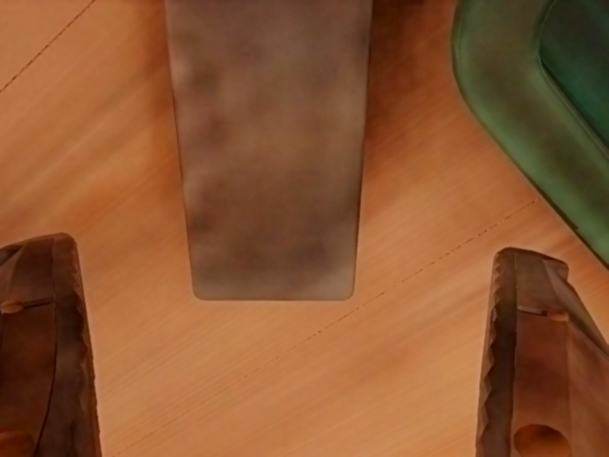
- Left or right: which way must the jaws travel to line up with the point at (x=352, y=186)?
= right
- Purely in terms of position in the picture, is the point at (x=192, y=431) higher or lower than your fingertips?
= lower
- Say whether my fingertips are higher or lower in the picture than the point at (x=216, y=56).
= lower
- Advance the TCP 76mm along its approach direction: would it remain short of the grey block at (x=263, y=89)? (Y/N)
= N
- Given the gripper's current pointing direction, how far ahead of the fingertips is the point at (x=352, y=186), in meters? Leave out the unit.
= 0.055
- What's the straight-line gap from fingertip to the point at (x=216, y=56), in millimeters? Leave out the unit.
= 65
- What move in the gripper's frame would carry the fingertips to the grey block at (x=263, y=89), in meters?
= 0.008 to the left, 0.033 up, 0.048 forward
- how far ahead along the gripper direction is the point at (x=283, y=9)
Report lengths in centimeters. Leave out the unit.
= 4.4
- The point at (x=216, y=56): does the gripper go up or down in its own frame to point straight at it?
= up
